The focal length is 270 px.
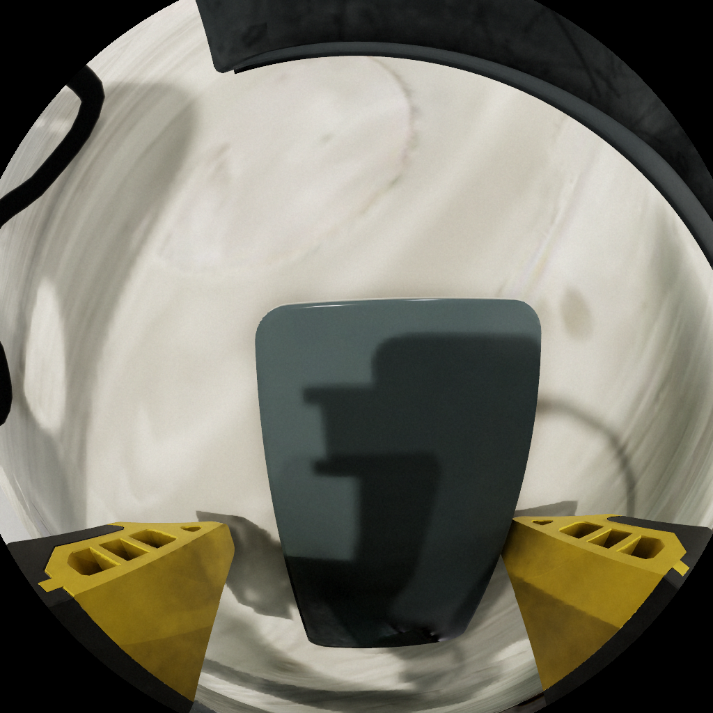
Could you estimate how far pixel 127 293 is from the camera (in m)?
0.07

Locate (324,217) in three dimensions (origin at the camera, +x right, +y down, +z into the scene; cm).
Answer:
(-0.9, -3.9, 7.0)

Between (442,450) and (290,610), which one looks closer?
(442,450)

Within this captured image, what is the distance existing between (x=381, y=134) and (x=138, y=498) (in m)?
0.17

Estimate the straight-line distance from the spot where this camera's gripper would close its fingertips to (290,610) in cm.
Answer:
7.0

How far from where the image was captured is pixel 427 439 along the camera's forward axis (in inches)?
2.49

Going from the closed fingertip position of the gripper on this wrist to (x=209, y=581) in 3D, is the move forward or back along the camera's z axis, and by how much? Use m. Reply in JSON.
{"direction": "back", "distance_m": 0.019}

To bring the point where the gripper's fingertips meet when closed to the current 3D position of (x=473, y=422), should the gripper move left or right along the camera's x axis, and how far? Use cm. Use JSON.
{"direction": "right", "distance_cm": 2.5}

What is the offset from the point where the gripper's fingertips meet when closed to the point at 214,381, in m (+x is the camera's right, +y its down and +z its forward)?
(-0.048, -0.054, 0.004)

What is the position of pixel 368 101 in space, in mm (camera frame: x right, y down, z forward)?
(4, -87, 65)

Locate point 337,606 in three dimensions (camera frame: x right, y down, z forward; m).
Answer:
(-0.007, 0.093, 0.072)

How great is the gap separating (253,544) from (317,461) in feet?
0.19

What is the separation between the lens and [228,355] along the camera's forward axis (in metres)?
0.07

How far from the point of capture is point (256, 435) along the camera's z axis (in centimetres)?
7.7

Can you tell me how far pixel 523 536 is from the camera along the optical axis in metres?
0.06

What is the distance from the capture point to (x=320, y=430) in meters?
0.06

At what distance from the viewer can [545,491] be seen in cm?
7.7

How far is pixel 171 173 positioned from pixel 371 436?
0.372 feet

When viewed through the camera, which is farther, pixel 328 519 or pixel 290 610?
pixel 290 610

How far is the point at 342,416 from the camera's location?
0.208ft

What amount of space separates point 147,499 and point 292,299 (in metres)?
0.11

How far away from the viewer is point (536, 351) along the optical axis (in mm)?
60

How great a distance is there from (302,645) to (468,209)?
0.22 metres

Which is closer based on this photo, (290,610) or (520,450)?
(520,450)
